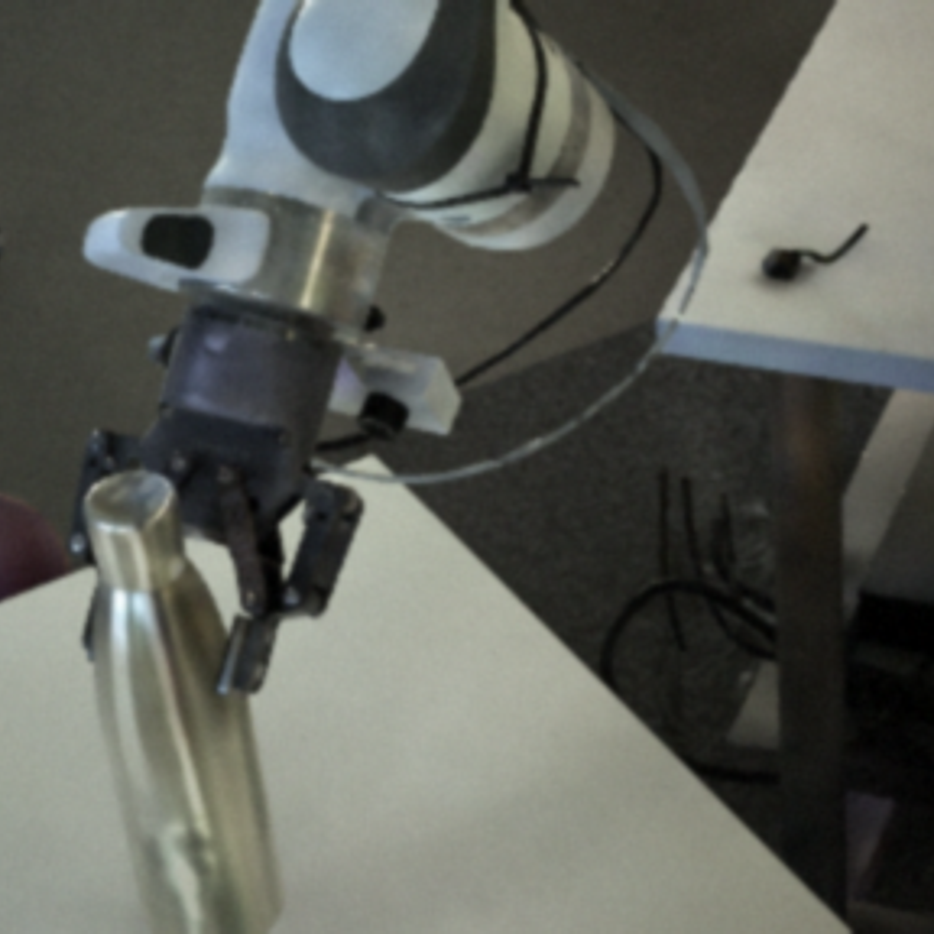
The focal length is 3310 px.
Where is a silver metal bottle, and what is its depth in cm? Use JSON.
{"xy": [202, 864], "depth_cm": 151.7}
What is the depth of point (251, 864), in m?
1.529
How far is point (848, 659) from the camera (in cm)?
231.6
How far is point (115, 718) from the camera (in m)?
1.482
